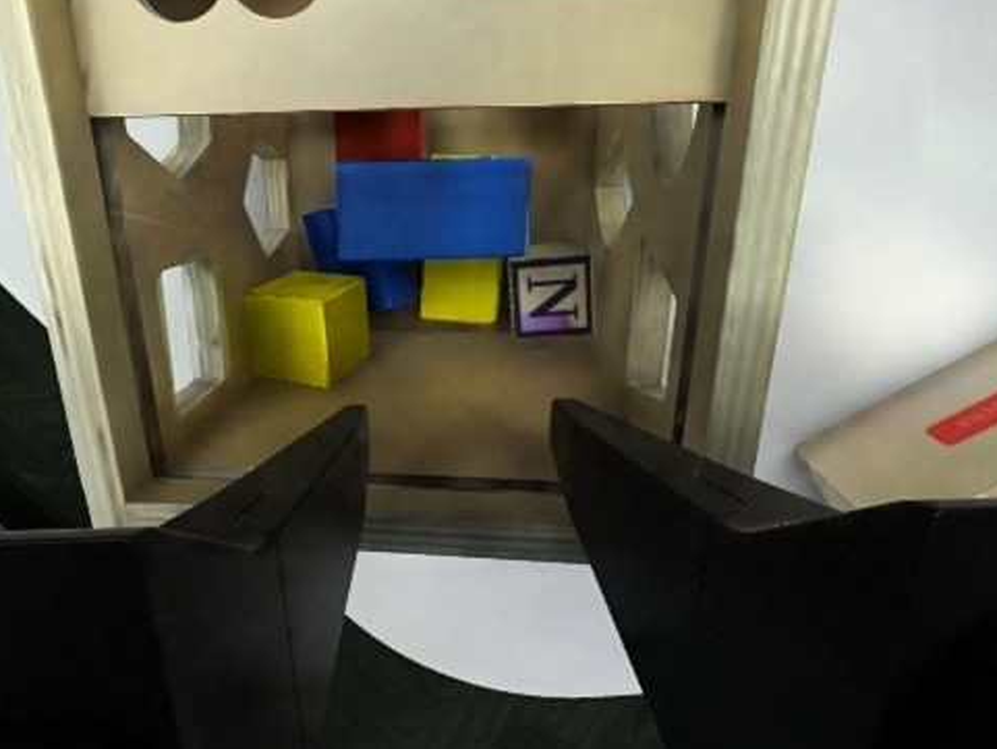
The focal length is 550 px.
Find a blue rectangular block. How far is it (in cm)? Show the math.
Position in the image: (461, 220)
Opposite edges: (336, 211), (530, 207)
Size in the image = √((530 − 336)² + (211 − 207)²) = 194 px
True size ≈ 5.8 cm
Depth = focal length × true size / size in the image = 550 × 5.8 / 194 = 16.4 cm
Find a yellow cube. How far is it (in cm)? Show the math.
Position in the image: (301, 318)
Opposite edges: (249, 329), (368, 329)
Size in the image = 368 − 249 = 119 px
True size ≈ 4.0 cm
Depth = focal length × true size / size in the image = 550 × 4.0 / 119 = 18.5 cm
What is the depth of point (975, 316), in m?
0.225
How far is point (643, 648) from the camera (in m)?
0.074
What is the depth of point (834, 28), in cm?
20.2
